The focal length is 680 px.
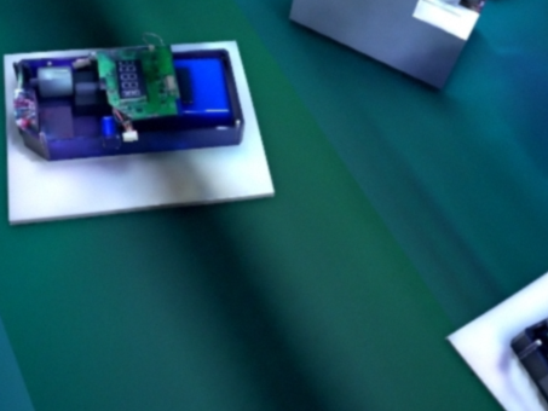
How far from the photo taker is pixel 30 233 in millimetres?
587

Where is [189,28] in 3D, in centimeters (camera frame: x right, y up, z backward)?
(-9.1, 19.1, -73.9)

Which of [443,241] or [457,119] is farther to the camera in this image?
[457,119]

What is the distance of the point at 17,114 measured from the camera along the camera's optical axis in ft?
1.969

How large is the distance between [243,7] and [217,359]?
0.407m

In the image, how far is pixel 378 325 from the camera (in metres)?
0.586

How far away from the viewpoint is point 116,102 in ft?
2.005

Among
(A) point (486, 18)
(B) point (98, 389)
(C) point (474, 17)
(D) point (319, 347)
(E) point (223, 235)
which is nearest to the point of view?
(B) point (98, 389)

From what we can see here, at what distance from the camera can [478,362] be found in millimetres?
577

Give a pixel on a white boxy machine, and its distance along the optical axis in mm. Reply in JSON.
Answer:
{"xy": [422, 1], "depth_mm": 692}

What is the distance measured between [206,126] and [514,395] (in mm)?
359

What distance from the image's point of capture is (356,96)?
720mm

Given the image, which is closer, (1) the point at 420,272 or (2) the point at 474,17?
(1) the point at 420,272

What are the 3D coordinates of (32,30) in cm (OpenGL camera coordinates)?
(-24.9, 18.0, -70.7)

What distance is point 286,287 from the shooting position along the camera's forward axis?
0.594m

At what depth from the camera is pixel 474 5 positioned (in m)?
0.708

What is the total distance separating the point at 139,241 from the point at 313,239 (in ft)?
0.510

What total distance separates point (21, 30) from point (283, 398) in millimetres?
457
